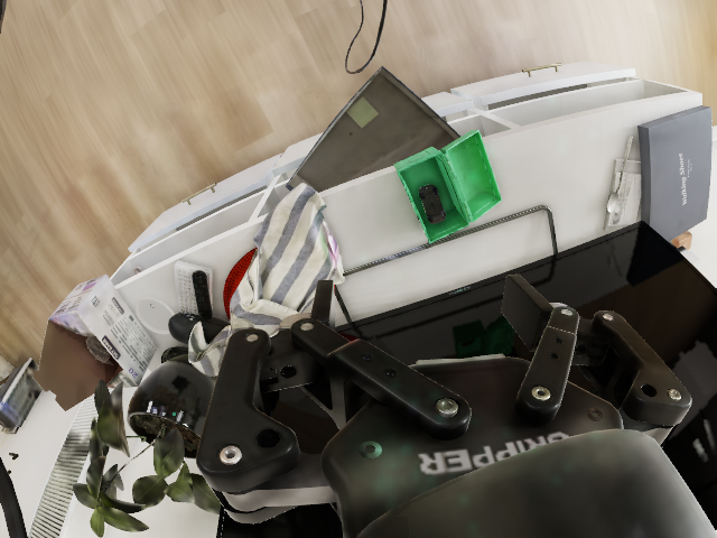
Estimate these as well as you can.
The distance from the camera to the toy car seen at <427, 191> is 21.7 inches.
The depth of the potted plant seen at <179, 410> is 23.4 inches.
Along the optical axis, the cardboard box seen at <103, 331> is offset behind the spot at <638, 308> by 6.7 inches.
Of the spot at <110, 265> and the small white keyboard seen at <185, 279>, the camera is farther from the spot at <110, 265>.
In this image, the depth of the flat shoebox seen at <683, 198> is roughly 20.5 inches.
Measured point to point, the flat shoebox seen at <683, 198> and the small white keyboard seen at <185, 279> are 45.4 inches apart.
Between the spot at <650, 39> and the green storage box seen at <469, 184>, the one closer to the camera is the green storage box seen at <469, 184>.
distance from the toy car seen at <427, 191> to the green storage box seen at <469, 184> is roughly 3.2 inches
